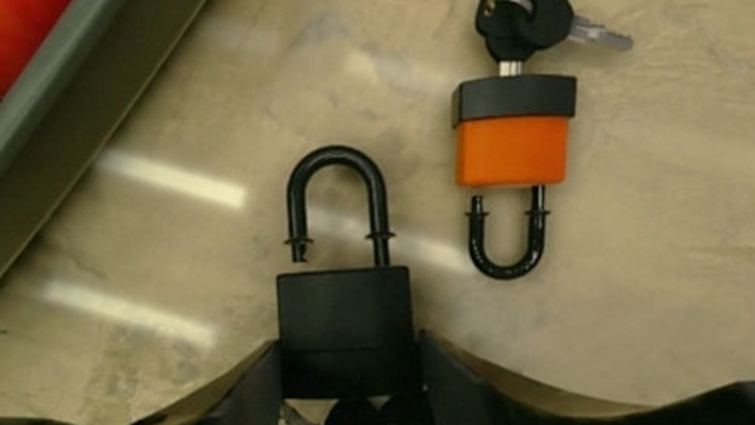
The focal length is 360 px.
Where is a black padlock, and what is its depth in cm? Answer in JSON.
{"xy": [321, 341], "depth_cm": 13.6}
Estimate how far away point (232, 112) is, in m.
0.17
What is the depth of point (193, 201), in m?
0.18
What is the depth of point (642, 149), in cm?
16.3
